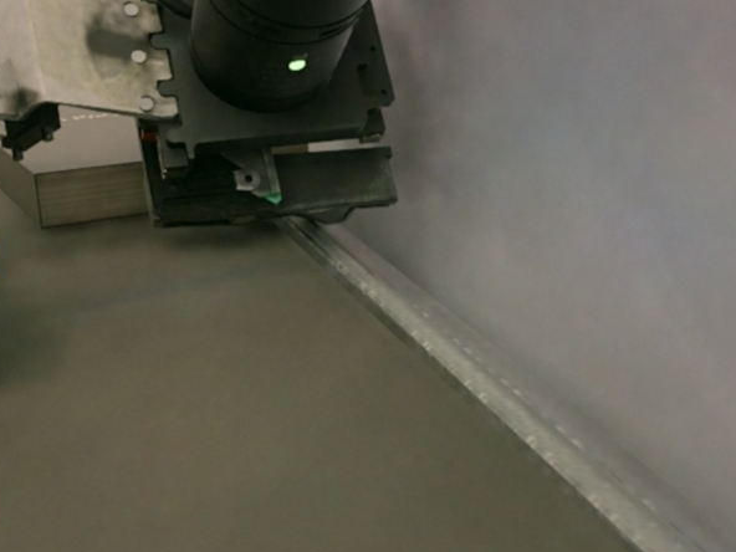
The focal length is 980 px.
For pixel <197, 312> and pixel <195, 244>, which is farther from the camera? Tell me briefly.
Pixel <195, 244>.
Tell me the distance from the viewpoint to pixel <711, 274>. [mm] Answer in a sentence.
Its depth is about 251 mm.
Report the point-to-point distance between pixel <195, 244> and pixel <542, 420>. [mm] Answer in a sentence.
The distance is about 181 mm.
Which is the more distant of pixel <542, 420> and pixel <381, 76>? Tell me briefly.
Pixel <381, 76>, I'd say.
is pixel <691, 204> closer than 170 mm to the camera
no
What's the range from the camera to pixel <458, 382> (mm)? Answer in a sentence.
I'd estimate 283 mm.
